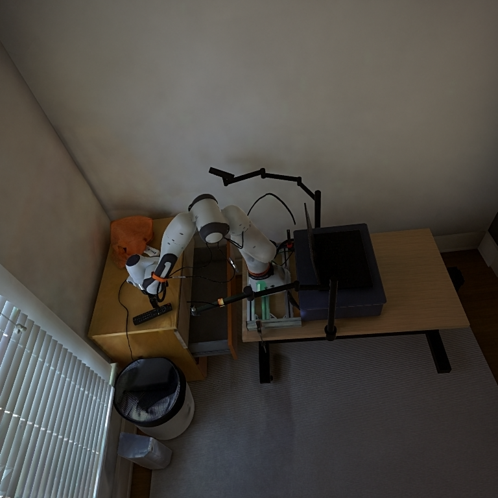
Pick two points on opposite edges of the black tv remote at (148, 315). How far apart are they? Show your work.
True span ~ 21.2 cm
Edge pixels: (133, 322), (171, 306)
Span in pixels = sqrt((171 - 133)**2 + (322 - 306)**2) = 41 px
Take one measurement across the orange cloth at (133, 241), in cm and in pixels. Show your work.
True span ~ 23.7 cm
Edge pixels: (110, 242), (151, 241)
Span in pixels = sqrt((151 - 110)**2 + (242 - 241)**2) = 41 px
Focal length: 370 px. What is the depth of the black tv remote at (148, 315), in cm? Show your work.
Depth = focal length * true span / span in pixels = 370 * 21.2 / 41 = 191.3 cm
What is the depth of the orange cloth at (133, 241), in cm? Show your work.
Depth = focal length * true span / span in pixels = 370 * 23.7 / 41 = 213.9 cm
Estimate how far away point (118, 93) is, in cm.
185.3
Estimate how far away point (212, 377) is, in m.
2.529
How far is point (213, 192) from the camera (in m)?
2.380
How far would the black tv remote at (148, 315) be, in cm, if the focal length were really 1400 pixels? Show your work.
Depth = focal length * true span / span in pixels = 1400 * 21.2 / 41 = 723.9 cm
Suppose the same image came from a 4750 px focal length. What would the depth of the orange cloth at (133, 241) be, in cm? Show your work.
Depth = focal length * true span / span in pixels = 4750 * 23.7 / 41 = 2745.7 cm
